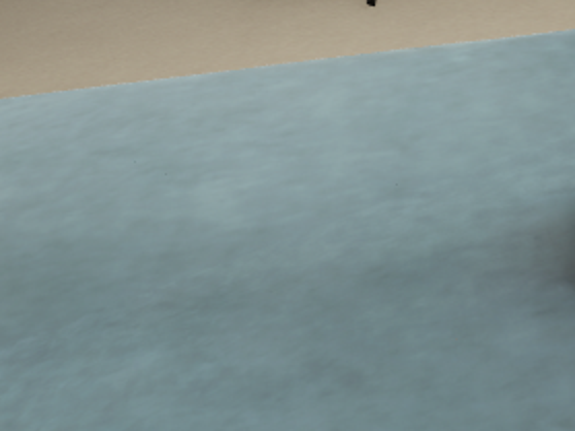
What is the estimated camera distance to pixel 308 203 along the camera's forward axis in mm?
526

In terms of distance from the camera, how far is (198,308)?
450mm

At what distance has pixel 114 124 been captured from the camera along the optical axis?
0.670m

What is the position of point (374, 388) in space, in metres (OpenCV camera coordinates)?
(0.031, 0.063, 0.380)

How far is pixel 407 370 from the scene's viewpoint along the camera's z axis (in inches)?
15.24

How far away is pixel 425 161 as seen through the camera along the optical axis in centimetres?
54.9

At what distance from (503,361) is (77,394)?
16.2 centimetres

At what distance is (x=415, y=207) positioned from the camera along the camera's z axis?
505 mm

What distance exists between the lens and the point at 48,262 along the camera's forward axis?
510 mm

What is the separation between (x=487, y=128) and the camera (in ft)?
1.890

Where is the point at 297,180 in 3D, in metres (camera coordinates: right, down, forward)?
(0.006, -0.018, 0.553)

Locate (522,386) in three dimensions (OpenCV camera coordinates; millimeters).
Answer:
(83, 60, 368)

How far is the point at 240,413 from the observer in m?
0.379
